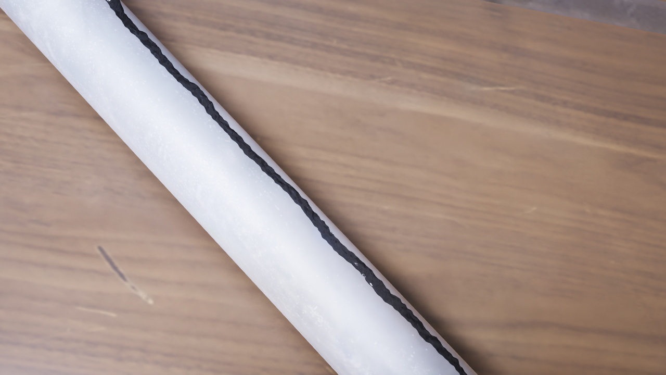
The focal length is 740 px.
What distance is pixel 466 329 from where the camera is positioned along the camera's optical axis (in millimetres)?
367

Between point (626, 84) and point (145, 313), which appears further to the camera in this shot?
point (626, 84)

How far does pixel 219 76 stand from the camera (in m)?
0.391

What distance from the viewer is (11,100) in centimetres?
36.9

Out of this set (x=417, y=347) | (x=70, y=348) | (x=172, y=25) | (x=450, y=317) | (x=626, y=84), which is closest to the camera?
(x=417, y=347)

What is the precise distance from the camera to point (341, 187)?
0.381 metres

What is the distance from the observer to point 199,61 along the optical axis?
1.285ft

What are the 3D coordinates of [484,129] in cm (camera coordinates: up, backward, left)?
(3.2, -40.5, -8.3)

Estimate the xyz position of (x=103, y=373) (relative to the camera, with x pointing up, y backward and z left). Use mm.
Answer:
(-84, -335, 104)

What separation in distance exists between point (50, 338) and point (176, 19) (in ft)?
0.578

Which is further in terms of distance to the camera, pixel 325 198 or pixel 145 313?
pixel 325 198

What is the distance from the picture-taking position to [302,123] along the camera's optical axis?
0.389 metres

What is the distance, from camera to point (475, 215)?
1.272 ft

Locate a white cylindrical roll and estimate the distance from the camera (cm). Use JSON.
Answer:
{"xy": [266, 240], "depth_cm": 32.2}

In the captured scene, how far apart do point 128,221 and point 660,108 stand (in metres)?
0.303

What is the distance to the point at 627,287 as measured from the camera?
38.8 centimetres

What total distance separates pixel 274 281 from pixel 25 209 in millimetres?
129

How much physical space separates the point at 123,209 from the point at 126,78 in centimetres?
6.6
